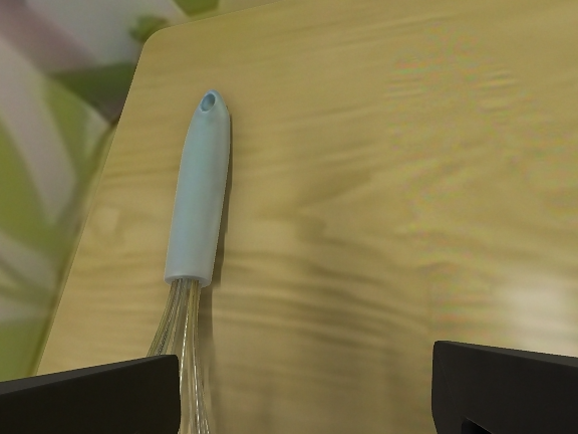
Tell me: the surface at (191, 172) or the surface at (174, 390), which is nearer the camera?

the surface at (174, 390)

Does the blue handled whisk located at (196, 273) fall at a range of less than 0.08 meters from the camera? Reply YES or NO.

NO

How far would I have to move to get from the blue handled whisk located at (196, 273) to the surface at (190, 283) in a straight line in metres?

0.012 meters

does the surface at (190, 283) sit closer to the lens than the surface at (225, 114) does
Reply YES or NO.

YES

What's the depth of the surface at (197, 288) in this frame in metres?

0.181 meters

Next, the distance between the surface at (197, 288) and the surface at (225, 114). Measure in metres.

0.107 meters

